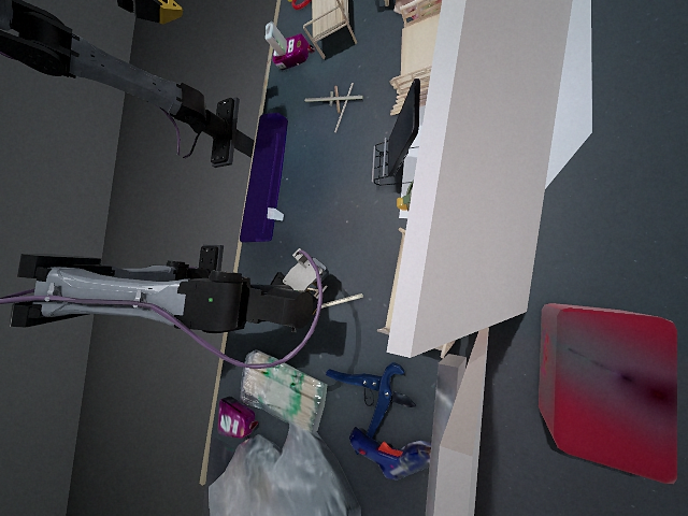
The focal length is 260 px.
Compare the purple rectangular slab at (268, 152) with the dark red container at (608, 397): which one is closer to the camera? dark red container
Nearer to camera: the blue glue gun at (398, 462), or the black phone at (406, 130)? black phone
Estimate how far from the lens the surface at (202, 235) is. Answer in cm. Number only. 201.8
What is the true 3D distance from the dark red container at (608, 397) to the purple rectangular slab at (268, 152) in cm? Number only. 80.3
closer one? the surface at (568, 315) / the surface at (298, 495) surface at (568, 315)
Quick one: depth of the surface at (47, 294) in cm? Number only. 32.5
